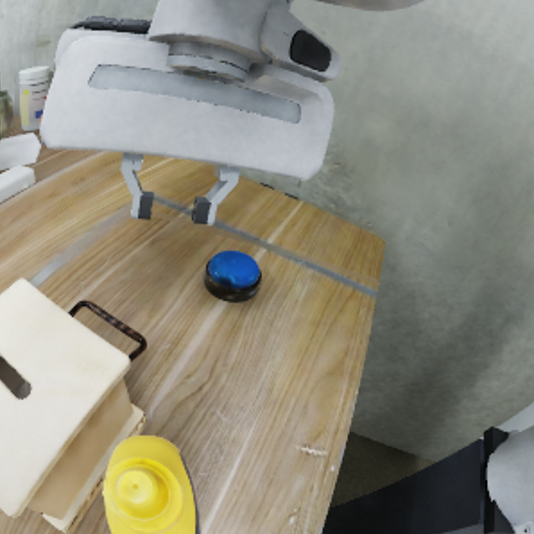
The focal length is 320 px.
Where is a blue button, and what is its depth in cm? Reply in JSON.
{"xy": [223, 269], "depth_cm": 43.5}
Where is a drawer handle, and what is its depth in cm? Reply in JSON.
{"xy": [72, 312], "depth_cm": 27.7}
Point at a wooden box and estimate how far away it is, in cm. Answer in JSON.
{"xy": [72, 422], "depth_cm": 16.3}
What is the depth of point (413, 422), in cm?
115.7
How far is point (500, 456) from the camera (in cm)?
36.2
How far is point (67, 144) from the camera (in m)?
0.14
